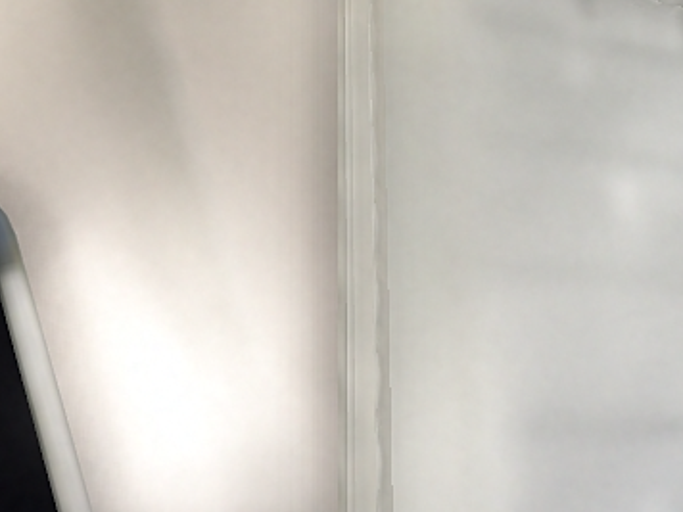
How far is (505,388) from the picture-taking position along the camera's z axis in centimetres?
13.4

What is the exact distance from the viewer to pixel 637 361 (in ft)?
0.482

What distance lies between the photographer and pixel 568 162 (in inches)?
6.14

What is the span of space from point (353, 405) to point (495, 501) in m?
0.039

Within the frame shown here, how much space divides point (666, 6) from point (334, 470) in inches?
5.72

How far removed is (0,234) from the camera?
0.100m

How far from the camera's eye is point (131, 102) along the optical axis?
0.411ft

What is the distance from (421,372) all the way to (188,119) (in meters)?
0.060

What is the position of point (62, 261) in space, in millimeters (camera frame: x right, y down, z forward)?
(-42, 1, 114)

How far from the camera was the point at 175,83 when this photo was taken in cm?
12.9

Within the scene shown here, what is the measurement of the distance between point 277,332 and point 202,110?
4.1 cm

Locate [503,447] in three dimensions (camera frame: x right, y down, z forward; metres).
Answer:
(0.029, 0.034, 0.130)

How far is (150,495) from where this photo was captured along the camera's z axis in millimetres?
109

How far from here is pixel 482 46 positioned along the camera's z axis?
0.512 ft

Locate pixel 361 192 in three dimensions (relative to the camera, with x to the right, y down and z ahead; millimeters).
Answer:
(3, -10, 116)

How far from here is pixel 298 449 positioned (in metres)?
0.119

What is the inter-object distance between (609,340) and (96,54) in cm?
11.0
